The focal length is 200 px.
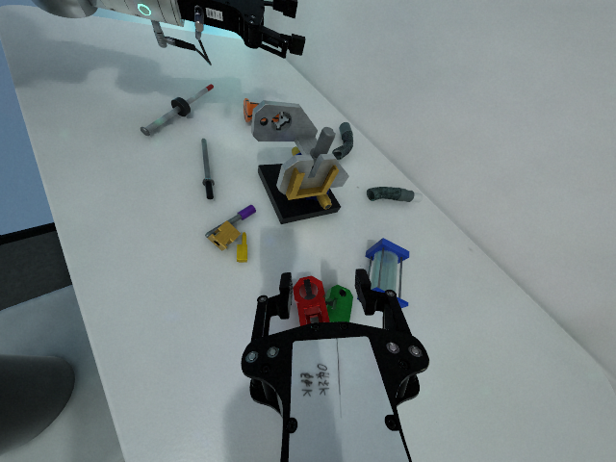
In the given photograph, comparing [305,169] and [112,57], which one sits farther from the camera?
[112,57]

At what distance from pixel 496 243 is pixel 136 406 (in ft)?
2.025

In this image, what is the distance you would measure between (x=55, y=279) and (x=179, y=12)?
1.059 meters

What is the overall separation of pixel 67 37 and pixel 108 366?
60.0 cm

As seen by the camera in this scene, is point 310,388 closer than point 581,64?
Yes

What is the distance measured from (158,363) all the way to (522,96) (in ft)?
2.014

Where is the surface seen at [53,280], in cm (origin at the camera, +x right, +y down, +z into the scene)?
(-96.6, 18.8, 74.3)

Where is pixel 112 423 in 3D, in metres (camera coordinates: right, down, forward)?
(-0.453, 0.444, 0.453)

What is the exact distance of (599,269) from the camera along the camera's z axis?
0.329m

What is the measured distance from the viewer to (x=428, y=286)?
330mm

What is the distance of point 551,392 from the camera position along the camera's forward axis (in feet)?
0.975

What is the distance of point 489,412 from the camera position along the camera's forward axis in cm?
25.2

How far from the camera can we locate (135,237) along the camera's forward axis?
0.751 ft

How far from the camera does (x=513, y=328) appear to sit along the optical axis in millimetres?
340

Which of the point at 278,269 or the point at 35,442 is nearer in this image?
the point at 278,269

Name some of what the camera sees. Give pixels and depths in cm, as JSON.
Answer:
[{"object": "mechanical component", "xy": [291, 189], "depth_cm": 22.4}, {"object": "cylinder", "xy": [379, 251], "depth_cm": 29.6}, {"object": "piston", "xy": [183, 106], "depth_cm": 33.8}, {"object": "dark grey ribbed pipe", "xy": [344, 128], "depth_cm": 47.6}, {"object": "bar", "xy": [208, 189], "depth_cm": 27.8}, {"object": "yoke", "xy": [303, 283], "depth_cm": 22.4}]

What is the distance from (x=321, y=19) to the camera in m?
0.523

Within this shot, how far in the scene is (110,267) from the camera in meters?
0.207
